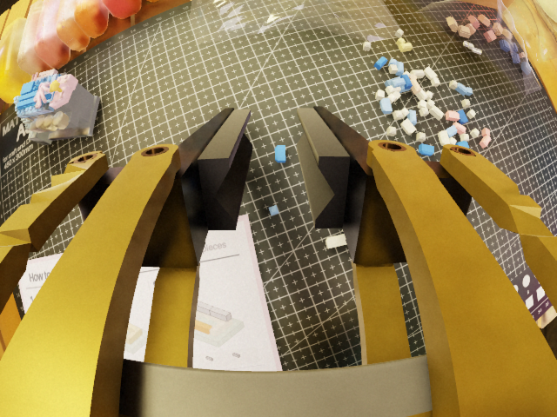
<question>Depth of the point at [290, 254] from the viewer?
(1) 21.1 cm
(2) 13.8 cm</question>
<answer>2</answer>
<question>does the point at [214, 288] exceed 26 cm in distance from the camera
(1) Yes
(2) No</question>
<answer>2</answer>
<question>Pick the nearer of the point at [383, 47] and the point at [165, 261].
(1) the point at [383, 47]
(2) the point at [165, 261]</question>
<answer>2</answer>
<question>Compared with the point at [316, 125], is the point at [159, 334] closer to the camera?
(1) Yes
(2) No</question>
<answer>1</answer>
